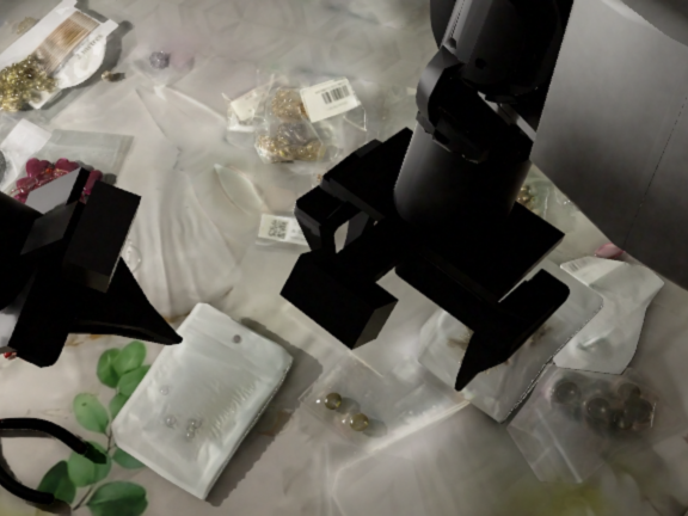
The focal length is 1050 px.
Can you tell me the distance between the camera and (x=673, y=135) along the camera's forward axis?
35.2cm

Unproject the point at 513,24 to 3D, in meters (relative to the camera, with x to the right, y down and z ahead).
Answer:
(0.065, -0.090, 0.405)

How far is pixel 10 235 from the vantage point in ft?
1.71

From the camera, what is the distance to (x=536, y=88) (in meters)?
0.42

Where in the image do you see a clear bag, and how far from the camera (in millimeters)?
(357, 395), 646 millimeters

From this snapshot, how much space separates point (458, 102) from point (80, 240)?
0.18m

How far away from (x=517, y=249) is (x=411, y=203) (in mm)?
58

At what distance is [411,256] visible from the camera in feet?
1.67

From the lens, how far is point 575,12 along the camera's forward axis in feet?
1.24

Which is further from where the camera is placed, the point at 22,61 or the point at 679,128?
the point at 22,61

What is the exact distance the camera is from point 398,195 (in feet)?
1.67

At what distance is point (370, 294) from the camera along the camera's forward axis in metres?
0.46

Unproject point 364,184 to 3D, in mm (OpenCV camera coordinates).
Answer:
(10, -36, 520)

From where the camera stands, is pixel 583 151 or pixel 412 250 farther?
pixel 412 250

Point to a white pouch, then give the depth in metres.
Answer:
(213, 376), 0.652 metres

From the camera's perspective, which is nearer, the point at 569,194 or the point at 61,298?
the point at 569,194

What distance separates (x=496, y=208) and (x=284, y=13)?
1.156 feet

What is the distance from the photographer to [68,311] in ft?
1.74

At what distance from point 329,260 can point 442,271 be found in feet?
0.23
